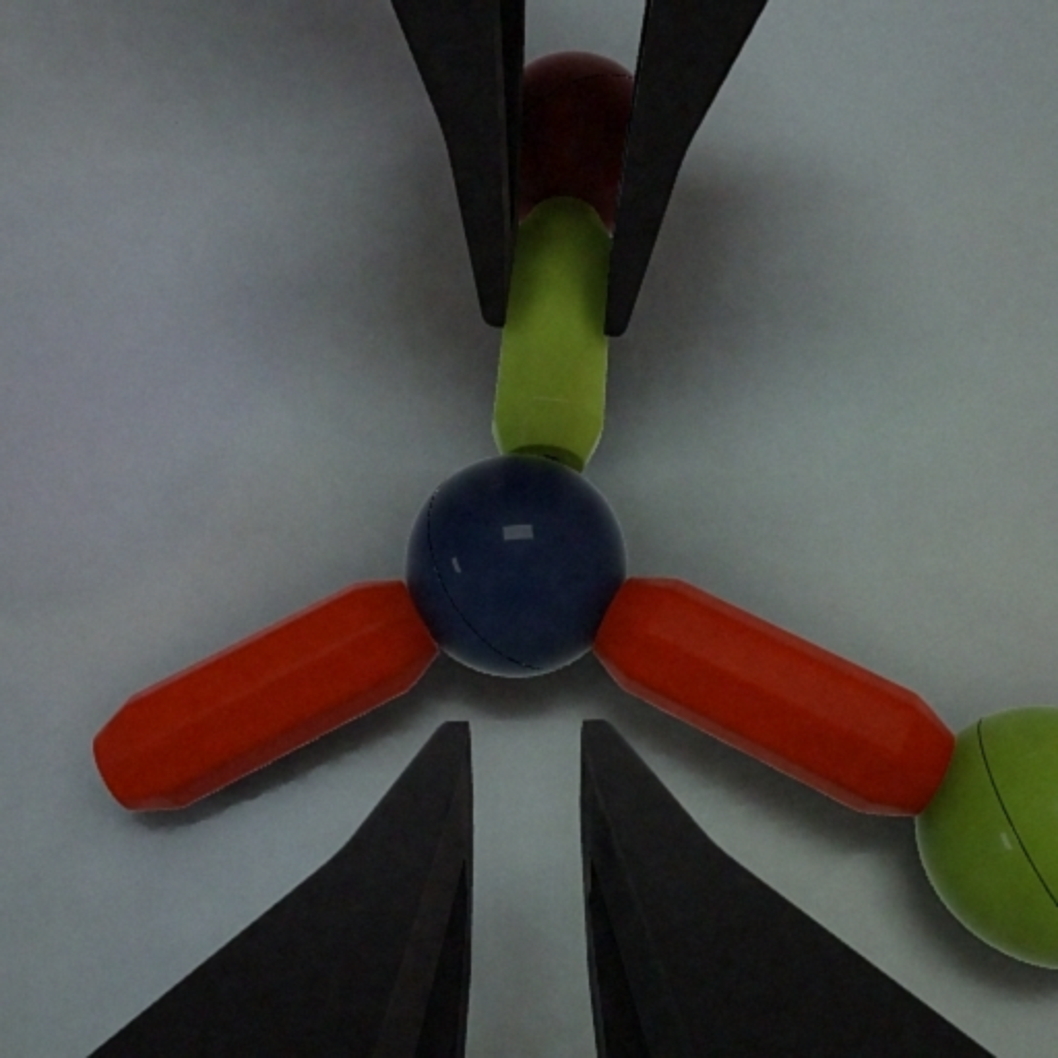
**Question:** check: width of the red stick at column 908, row 744 < 30mm?
**Answer:** yes

**Question:** How far should the jaws open to grab the dark blue ball at column 548, row 577, in millimetres?
**Answer:** 31mm

**Question:** Estimate the camera's range to the red stick at column 908, row 744. I need it in millimetres.
**Answer:** 136mm

**Question:** How long do you think the red stick at column 908, row 744 is, in millimetres?
**Answer:** 50mm

**Question:** Checking: how far is the dark blue ball at column 548, row 577 from my camera right now, in millimetres?
**Answer:** 142mm

